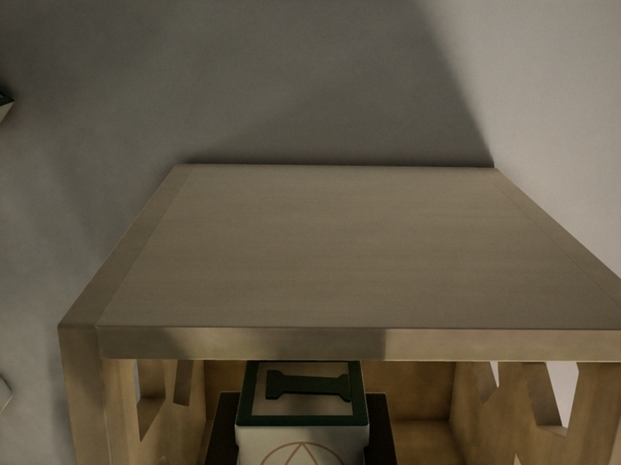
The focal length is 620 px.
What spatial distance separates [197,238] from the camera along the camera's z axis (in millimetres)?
186

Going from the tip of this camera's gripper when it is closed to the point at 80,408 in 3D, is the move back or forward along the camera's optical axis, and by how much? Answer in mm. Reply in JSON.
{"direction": "back", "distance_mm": 20}

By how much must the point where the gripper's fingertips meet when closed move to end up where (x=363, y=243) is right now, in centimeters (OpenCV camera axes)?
(1.8, -4.7, 2.1)

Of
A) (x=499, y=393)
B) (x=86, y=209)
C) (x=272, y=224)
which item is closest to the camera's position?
(x=272, y=224)

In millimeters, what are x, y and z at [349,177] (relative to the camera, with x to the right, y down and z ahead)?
(16, -22, 251)

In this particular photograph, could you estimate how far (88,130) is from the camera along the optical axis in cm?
26.4

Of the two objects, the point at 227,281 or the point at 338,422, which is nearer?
the point at 338,422

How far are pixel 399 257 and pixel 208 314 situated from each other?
0.196ft

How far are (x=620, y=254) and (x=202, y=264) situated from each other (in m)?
0.210

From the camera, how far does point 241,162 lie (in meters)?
0.270

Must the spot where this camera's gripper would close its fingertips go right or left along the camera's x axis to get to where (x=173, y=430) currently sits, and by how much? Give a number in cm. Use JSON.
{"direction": "left", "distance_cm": 4.8}

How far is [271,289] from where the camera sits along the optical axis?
0.507 ft

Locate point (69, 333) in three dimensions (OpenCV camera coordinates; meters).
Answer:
(-0.054, 0.023, 0.137)

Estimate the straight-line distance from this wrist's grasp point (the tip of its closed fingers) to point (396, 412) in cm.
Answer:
15.8

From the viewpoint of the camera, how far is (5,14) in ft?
0.809

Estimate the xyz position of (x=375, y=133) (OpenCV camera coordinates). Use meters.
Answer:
(0.028, -0.043, 0.266)

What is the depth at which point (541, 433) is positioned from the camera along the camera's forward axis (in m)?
0.194

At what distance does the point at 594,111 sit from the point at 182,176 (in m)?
0.175

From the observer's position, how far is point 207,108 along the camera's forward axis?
10.28 inches

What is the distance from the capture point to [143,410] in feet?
0.657

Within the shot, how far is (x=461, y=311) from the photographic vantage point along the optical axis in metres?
0.146

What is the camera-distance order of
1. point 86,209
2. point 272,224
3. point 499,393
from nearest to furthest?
point 272,224, point 499,393, point 86,209

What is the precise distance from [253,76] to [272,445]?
0.537ft

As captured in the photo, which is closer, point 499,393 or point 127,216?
point 499,393

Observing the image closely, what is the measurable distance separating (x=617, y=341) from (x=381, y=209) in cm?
9.3

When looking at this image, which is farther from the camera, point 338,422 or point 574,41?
point 574,41

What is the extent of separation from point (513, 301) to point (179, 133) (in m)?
0.166
